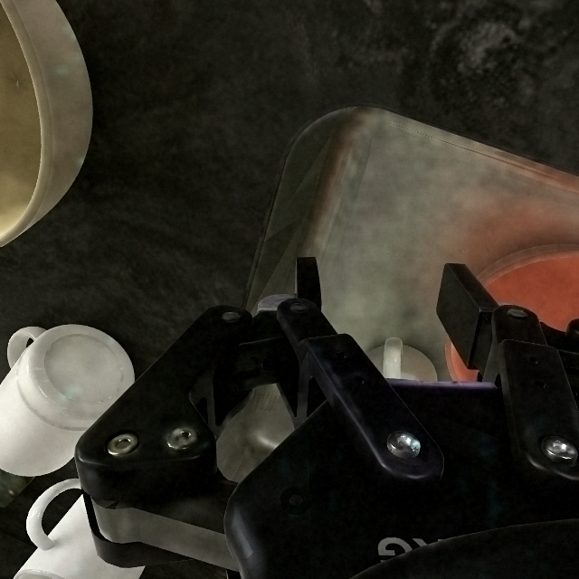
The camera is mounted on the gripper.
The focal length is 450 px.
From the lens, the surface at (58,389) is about 0.27 m away.
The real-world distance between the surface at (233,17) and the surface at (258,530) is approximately 0.21 m.
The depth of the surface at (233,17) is 0.21 m.
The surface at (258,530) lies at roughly 0.07 m from the camera.
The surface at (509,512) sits 0.07 m from the camera.
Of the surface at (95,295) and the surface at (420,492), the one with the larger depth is the surface at (95,295).
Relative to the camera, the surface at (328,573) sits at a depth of 0.06 m.
